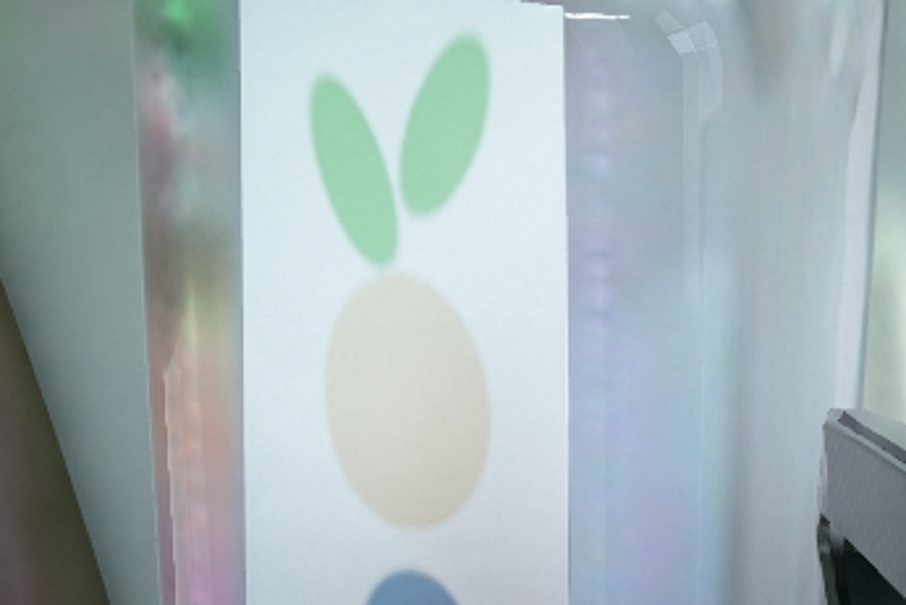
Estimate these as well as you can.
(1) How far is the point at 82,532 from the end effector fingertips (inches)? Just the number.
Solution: 4.1
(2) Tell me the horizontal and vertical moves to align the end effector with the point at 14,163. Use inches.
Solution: left 2.3 / up 0.1
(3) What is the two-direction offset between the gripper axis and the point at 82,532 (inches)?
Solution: left 2.1 / down 2.0
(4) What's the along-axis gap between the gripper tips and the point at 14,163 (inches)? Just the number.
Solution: 3.5
